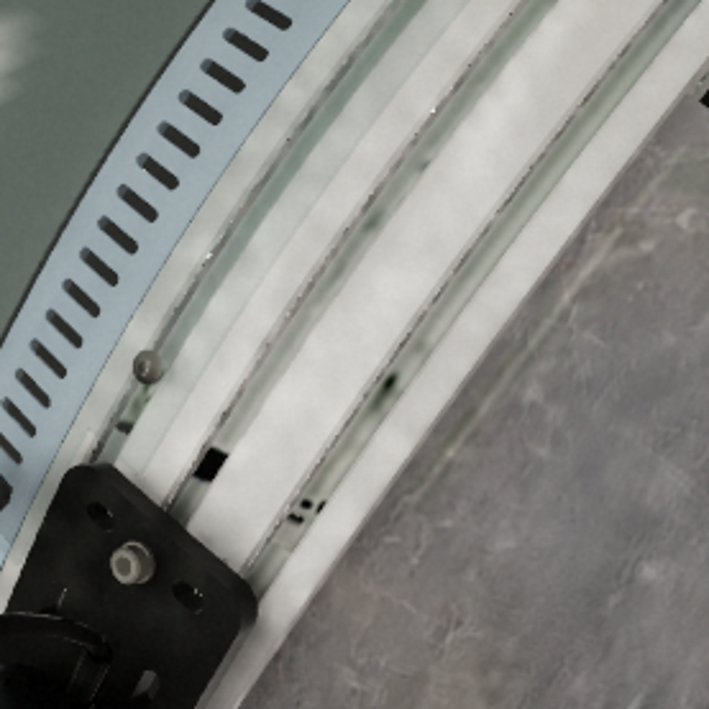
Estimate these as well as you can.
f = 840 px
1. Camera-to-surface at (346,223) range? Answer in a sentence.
As far as I can tell, the surface at (346,223) is 0.217 m from the camera.
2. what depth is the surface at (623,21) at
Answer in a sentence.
In camera coordinates, the surface at (623,21) has a depth of 0.194 m.
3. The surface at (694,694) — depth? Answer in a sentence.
Relative to the camera, the surface at (694,694) sits at a depth of 0.185 m.
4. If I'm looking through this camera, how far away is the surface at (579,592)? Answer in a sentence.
The distance between the lens and the surface at (579,592) is 0.197 m.
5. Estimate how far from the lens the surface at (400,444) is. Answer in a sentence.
The surface at (400,444) lies at roughly 0.209 m from the camera.
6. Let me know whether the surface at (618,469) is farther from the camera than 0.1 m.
Yes.
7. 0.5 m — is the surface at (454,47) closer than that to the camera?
Yes.
